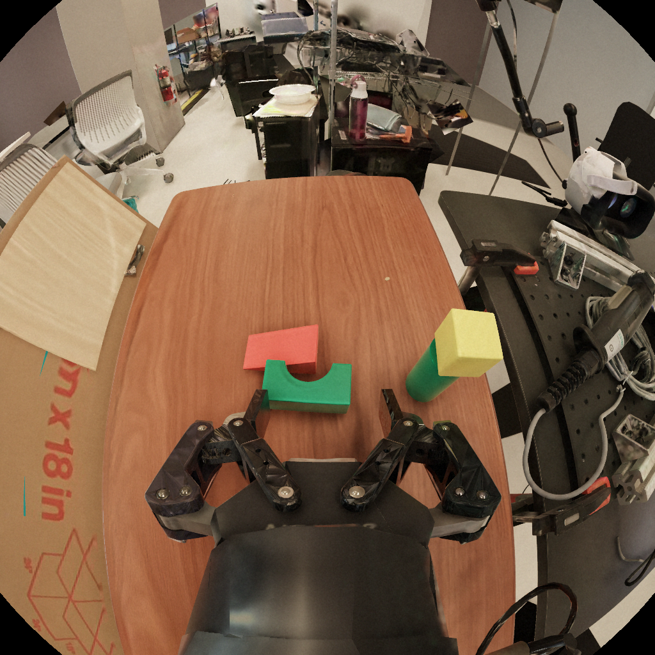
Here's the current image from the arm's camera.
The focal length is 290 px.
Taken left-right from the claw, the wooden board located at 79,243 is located 0.281 m to the left.
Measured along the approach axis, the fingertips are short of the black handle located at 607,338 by 0.015 m.
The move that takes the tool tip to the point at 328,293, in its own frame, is 0.003 m to the right, 0.055 m up and 0.089 m forward.
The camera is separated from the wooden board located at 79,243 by 0.236 m.
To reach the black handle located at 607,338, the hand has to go right.
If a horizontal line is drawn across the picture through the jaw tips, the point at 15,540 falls below it.
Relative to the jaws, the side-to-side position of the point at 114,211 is 0.275 m to the left.
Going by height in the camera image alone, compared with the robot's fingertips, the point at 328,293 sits higher.
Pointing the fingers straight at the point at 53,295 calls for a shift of 0.278 m to the left and 0.074 m up.
